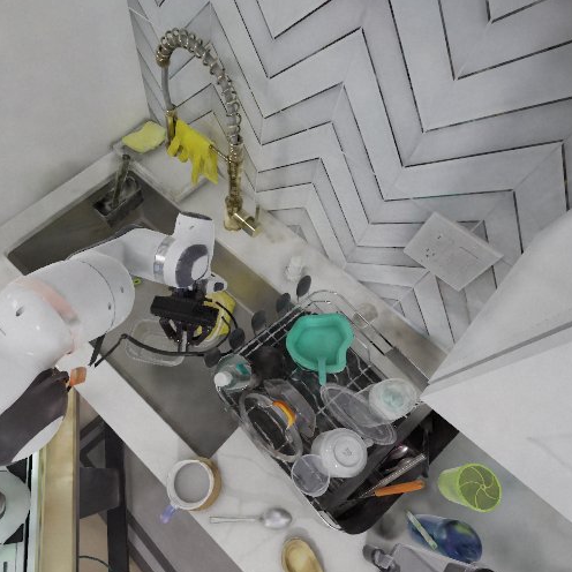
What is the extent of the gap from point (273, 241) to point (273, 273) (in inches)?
3.73

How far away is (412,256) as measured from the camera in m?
0.77

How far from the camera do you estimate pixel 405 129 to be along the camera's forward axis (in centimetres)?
62.5

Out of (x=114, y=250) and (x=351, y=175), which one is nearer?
(x=114, y=250)

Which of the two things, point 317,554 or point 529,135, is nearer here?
point 529,135

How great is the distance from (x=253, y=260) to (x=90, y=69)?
0.57m

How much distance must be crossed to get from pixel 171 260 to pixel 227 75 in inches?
15.87

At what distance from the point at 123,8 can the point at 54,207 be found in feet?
1.56

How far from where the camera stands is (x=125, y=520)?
4.157ft

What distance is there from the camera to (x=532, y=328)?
33.9 centimetres

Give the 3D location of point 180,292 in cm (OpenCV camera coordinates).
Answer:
(-23.9, 1.7, 78.7)

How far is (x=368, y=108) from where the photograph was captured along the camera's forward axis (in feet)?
2.10

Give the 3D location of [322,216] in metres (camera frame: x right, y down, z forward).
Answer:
(0.070, -0.152, 0.878)

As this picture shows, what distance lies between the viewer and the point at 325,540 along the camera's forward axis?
0.68 meters

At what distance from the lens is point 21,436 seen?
1.110 feet

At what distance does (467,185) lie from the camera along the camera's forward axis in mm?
621

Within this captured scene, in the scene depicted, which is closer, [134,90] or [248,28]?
[248,28]
